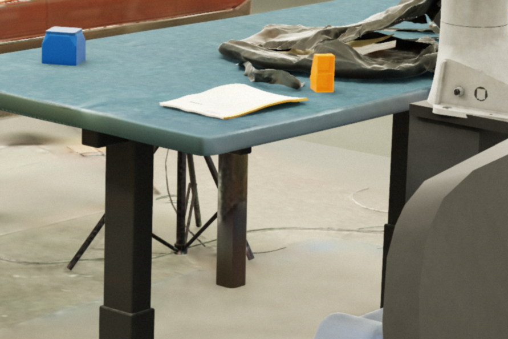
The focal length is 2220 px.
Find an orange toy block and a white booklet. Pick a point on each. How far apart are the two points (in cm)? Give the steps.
Orange toy block: pixel (325, 72), depth ≈ 379.6 cm
White booklet: pixel (230, 96), depth ≈ 367.6 cm
Offset in the image plane ≈ 16.7 cm
Depth offset = 379.6 - 367.6 = 12.0 cm
Distance = √(offset in the image plane² + depth offset²) = √(16.7² + 12.0²) = 20.6 cm
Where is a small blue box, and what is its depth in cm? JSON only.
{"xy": [56, 52], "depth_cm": 394.8}
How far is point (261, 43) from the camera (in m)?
4.15
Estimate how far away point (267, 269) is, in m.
5.61
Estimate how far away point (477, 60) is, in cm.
357.5
